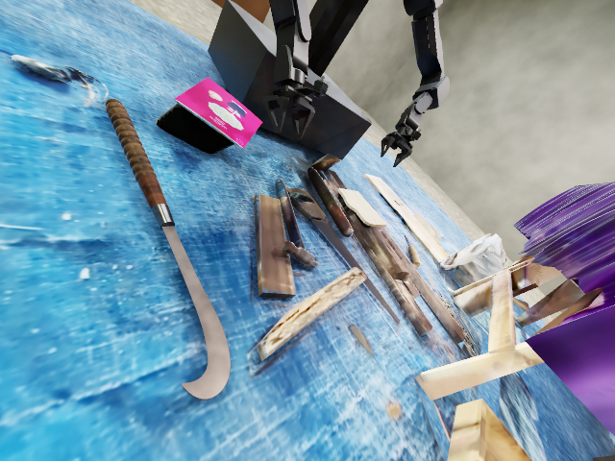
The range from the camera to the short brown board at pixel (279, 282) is 47.4 cm.
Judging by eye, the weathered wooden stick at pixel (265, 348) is 37.1 cm from the camera.
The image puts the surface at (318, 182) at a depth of 86.5 cm.
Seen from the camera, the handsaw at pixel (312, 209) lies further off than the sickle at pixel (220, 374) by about 42.3 cm.
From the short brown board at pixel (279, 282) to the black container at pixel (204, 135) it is 41.0 cm.
